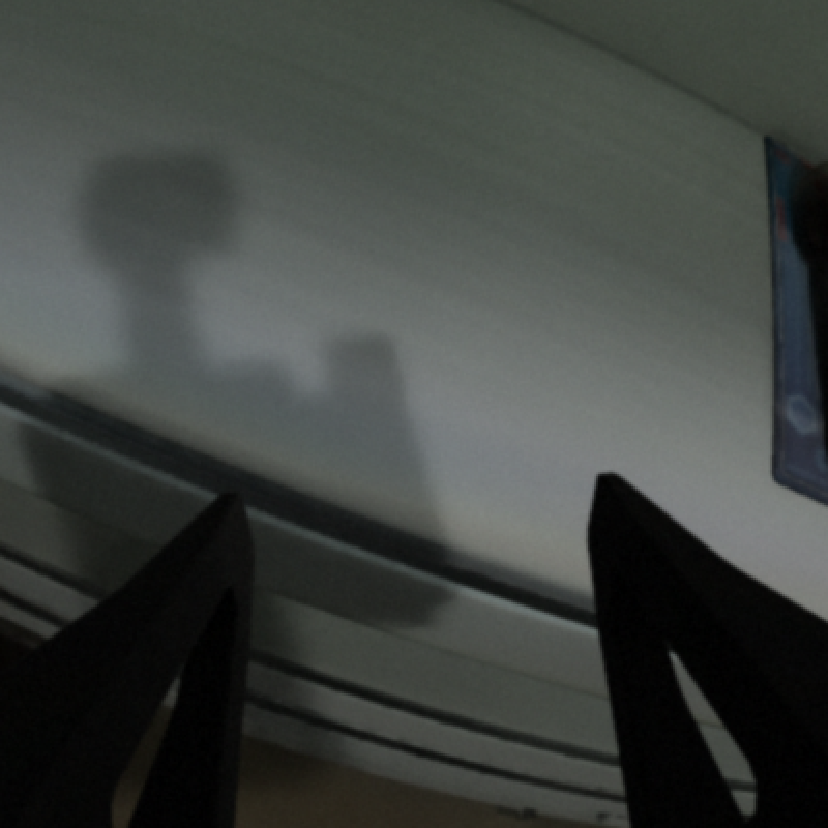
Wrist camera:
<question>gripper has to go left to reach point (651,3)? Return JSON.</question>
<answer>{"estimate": false}</answer>
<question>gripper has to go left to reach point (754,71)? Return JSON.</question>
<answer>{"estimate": false}</answer>
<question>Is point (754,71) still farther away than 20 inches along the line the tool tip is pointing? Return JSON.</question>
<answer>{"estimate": false}</answer>
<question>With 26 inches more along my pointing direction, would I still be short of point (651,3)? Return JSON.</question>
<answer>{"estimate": false}</answer>
